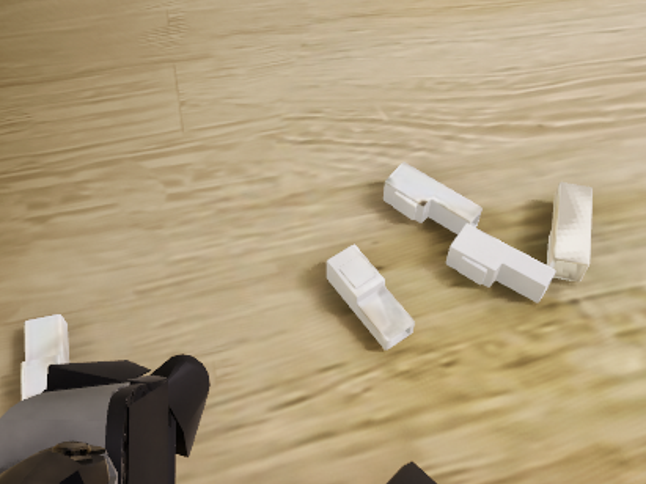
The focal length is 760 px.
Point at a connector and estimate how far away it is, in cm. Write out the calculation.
Position in the image: (571, 225)
Endpoints: (566, 279), (575, 183)
Size in the image = √((575 − 566)² + (279 − 183)²) = 96 px
Physical size ≈ 2.7 cm
Distance = focal length × physical size ÷ size in the image = 760 × 2.7 ÷ 96 = 21.4 cm
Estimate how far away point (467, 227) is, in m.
0.197
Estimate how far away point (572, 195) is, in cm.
20.3
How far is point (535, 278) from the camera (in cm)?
18.9
